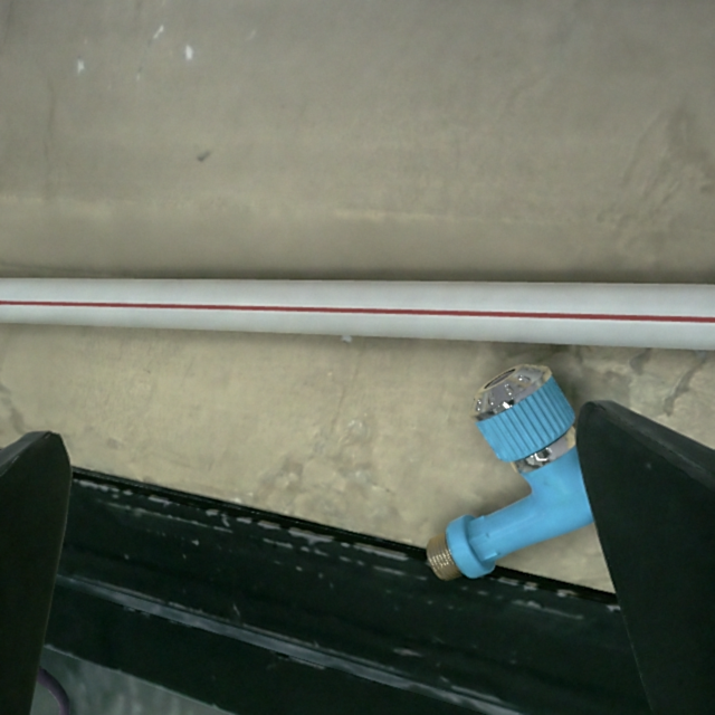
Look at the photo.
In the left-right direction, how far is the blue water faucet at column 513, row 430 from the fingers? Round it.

7 cm right

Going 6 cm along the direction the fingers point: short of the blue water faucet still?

Yes

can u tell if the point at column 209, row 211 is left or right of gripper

Left

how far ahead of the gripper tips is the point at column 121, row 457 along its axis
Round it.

About 18 cm

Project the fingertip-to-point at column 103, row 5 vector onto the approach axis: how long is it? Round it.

About 35 cm

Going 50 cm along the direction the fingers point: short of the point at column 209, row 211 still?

No

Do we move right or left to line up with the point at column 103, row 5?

Left

